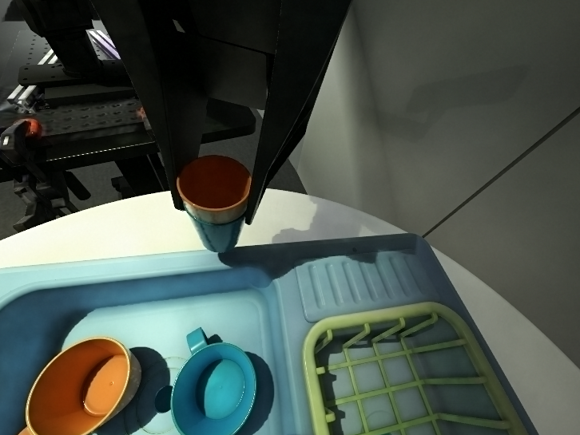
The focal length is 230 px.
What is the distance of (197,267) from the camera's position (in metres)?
0.193

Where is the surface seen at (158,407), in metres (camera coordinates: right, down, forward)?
(-0.120, 0.172, 0.209)

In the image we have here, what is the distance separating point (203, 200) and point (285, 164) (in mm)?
1885

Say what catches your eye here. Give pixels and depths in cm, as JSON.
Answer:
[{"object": "blue cup", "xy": [214, 377], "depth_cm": 19.9}, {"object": "orange cup", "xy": [59, 415], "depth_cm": 15.9}, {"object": "yellow green dish rack", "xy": [498, 393], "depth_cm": 16.5}, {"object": "teal cup", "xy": [208, 238], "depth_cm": 15.0}]

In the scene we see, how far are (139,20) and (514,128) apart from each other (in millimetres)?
762

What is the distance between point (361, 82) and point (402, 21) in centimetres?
25.5

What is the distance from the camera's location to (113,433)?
0.570 feet

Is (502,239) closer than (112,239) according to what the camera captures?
No

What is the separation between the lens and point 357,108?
3.487 ft

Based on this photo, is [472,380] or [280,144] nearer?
[280,144]

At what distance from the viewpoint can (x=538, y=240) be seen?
1.800ft

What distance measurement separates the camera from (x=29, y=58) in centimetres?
48.9

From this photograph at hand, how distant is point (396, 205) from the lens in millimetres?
952

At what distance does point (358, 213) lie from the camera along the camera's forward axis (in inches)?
15.04

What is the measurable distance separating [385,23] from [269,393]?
3.678ft

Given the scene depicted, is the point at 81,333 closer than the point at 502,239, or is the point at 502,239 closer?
the point at 81,333

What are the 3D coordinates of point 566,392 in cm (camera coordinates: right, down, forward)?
(31.9, 20.2, 27.1)

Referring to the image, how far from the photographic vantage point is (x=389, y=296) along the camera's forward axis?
0.201 metres
